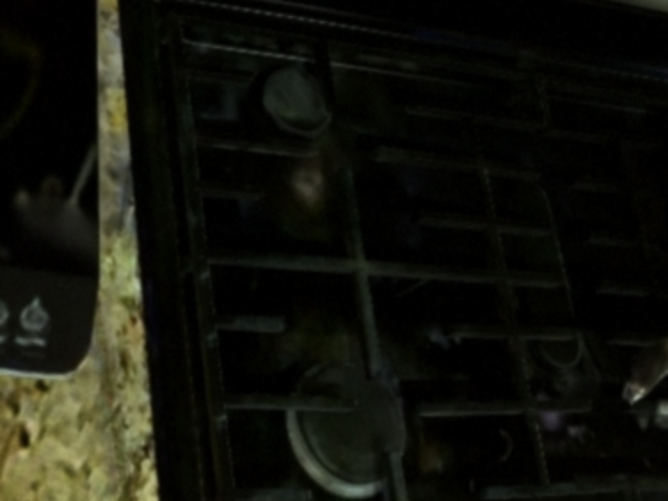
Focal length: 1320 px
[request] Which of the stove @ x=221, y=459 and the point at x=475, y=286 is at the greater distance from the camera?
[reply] The point at x=475, y=286.
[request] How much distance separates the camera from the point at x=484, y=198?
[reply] 1078mm.
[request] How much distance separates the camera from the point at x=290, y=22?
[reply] 1063mm.
